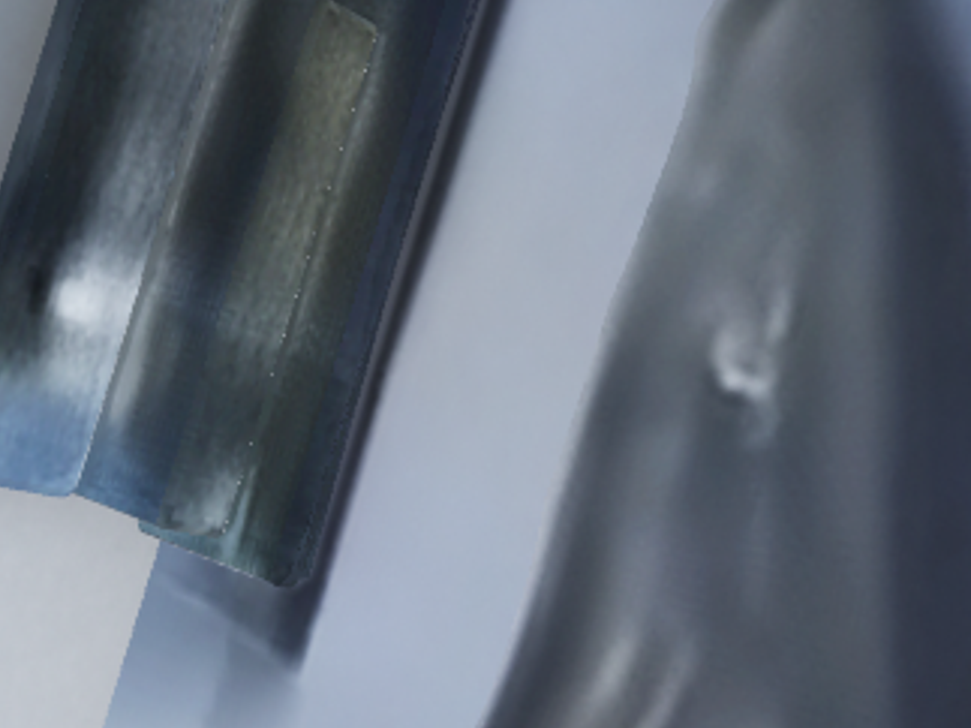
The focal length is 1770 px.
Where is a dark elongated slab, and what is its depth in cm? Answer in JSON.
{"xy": [13, 374], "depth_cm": 31.6}
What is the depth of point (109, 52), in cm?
31.7
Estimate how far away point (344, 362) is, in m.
0.337
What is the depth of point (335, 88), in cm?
33.6
